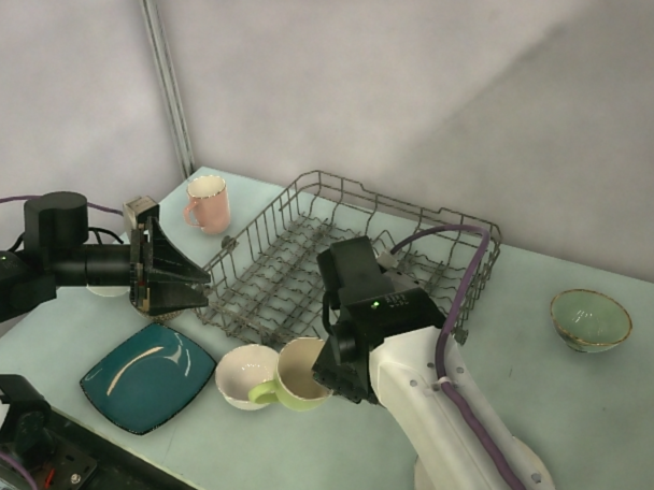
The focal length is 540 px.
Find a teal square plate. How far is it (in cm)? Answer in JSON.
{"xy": [164, 354], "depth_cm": 95.5}
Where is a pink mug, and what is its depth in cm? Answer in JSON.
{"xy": [210, 202], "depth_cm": 113.1}
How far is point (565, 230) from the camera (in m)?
1.05
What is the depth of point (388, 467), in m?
0.78
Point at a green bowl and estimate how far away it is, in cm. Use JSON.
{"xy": [589, 314], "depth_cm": 93.2}
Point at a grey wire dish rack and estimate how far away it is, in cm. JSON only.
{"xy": [231, 245], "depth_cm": 104.5}
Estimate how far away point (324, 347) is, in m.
0.60
